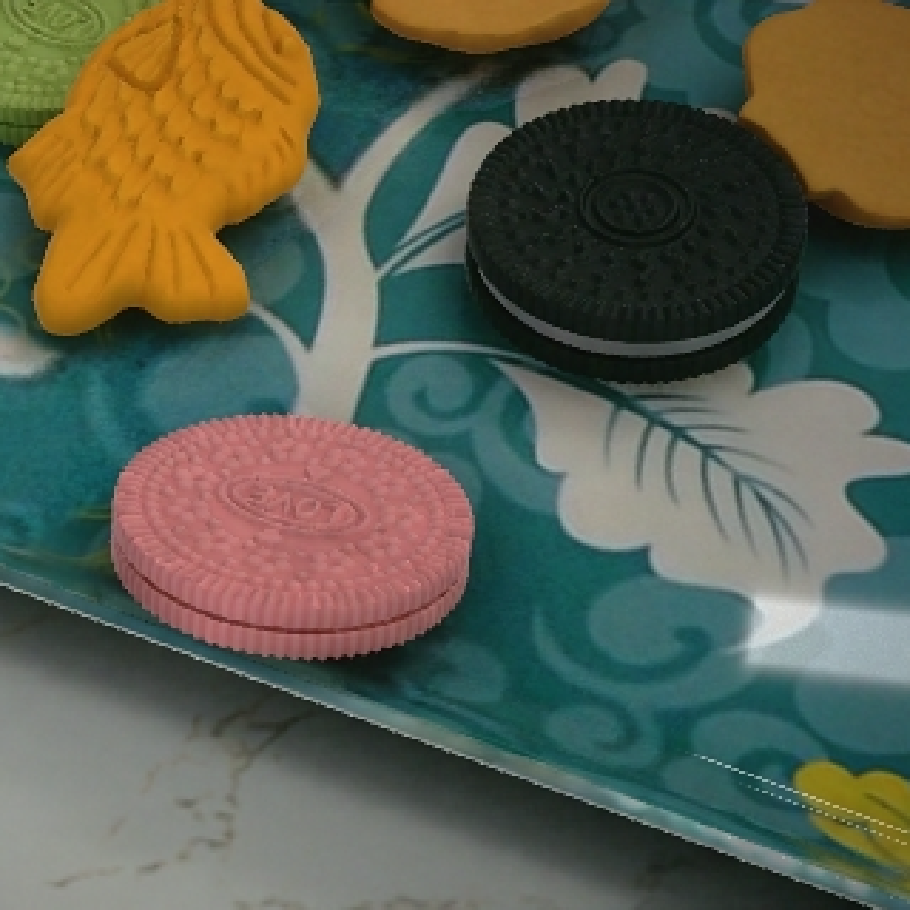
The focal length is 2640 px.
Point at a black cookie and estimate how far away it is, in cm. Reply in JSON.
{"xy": [715, 211], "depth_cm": 36.0}
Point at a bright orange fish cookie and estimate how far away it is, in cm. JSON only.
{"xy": [200, 83], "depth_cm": 37.7}
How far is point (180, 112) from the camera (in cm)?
37.4
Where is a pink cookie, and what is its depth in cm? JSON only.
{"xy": [282, 504], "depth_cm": 32.6}
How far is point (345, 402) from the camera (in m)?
0.356
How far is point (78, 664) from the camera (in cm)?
33.4
